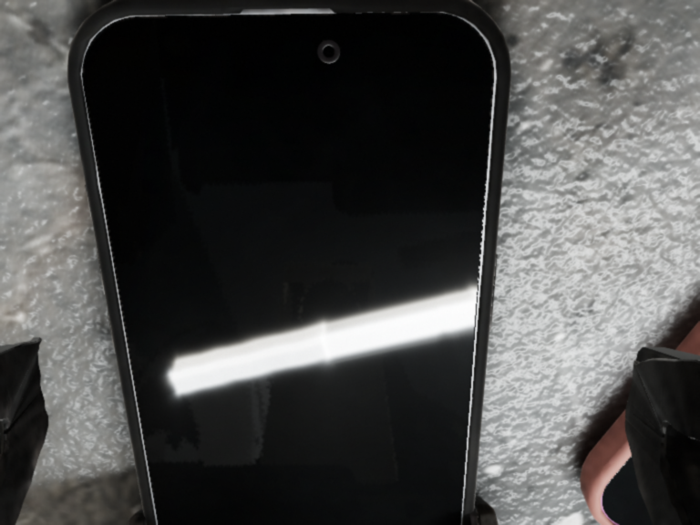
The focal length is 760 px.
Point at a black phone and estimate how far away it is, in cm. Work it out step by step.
Pixel: (225, 235)
Edges: (113, 266), (482, 266)
Size in pixels = 482 − 113 = 369 px
Real size ≈ 7.0 cm
Distance from the camera = focal length × real size ÷ size in pixels = 760 × 7.0 ÷ 369 = 14.4 cm
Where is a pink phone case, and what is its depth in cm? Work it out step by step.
Pixel: (597, 477)
Edges: (594, 517), (615, 421)
Size in pixels = √((615 − 594)² + (517 − 421)²) = 98 px
Real size ≈ 2.3 cm
Distance from the camera = focal length × real size ÷ size in pixels = 760 × 2.3 ÷ 98 = 17.8 cm
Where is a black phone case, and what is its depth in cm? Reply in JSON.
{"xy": [77, 48], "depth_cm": 12.5}
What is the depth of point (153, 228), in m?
0.14
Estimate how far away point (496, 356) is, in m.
0.17
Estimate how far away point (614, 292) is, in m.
0.16
